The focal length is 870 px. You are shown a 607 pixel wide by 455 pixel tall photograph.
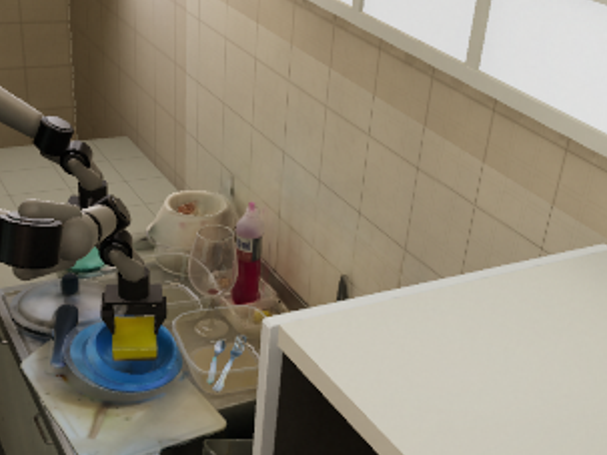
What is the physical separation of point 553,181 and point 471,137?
0.617 ft

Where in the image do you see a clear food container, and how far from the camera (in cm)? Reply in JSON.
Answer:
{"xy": [211, 329], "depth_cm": 188.1}

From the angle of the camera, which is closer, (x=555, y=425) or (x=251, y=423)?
(x=555, y=425)

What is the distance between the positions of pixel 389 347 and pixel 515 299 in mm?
191

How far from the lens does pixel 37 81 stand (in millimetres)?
3304

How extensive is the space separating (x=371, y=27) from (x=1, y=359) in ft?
4.89

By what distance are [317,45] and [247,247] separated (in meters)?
0.47

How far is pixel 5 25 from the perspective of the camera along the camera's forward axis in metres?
3.17

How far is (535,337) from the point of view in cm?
87.3

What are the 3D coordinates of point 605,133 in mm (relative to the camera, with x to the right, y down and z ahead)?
(391, -122, 1101)

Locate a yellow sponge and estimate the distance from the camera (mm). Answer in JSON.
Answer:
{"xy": [127, 339], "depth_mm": 1650}

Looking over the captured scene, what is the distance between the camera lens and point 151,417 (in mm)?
1640

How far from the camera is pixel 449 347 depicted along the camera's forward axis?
33.16 inches

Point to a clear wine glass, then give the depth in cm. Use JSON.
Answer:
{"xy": [213, 245], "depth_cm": 180.0}

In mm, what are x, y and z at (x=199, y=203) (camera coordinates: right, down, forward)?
(-255, -57, 2201)

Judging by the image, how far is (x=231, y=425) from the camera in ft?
5.67

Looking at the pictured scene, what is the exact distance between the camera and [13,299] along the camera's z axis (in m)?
1.95

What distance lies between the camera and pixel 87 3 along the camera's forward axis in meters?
3.04
